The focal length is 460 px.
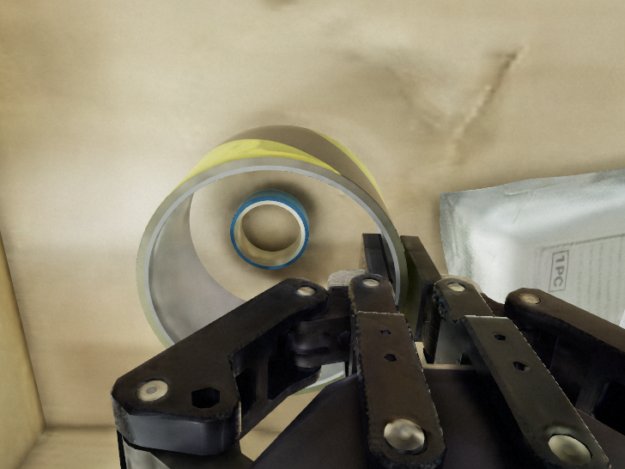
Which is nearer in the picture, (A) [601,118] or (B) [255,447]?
(A) [601,118]

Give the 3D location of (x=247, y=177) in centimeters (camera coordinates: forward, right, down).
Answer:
(20.6, -2.9, -2.5)

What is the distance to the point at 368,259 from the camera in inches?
5.72

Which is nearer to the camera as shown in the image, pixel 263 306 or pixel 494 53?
pixel 263 306

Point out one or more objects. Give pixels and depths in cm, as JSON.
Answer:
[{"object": "tape roll", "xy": [190, 289], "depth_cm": 18.1}]

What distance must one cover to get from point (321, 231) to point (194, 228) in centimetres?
5.9

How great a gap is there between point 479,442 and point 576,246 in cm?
15.6

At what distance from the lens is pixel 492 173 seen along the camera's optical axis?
20.7cm

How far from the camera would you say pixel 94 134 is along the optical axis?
0.652ft

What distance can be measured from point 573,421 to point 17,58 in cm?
22.0

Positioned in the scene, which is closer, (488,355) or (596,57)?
(488,355)

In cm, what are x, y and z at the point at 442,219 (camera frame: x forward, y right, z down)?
(20.3, 5.7, -0.7)

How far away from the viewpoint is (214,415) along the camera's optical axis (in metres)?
0.079

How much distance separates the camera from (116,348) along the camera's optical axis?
0.240 metres

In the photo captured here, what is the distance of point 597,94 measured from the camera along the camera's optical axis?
7.64 inches

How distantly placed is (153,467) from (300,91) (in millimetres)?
151

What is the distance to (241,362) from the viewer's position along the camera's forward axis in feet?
0.326

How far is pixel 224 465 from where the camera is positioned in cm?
8.0
